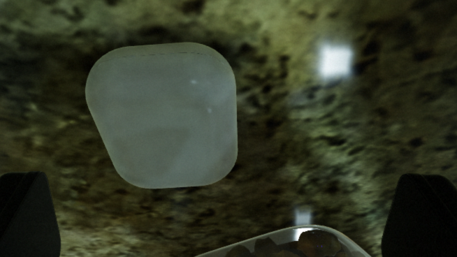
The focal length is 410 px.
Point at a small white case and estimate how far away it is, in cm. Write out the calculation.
Position in the image: (133, 89)
Edges: (94, 120), (236, 111)
Size in pixels = sqrt((236 - 94)^2 + (120 - 111)^2) = 142 px
True size ≈ 4.1 cm
Distance from the camera = focal length * true size / size in pixels = 410 * 4.1 / 142 = 11.8 cm
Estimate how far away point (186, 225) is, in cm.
21.6
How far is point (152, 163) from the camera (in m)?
0.13
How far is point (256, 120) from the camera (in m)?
0.15
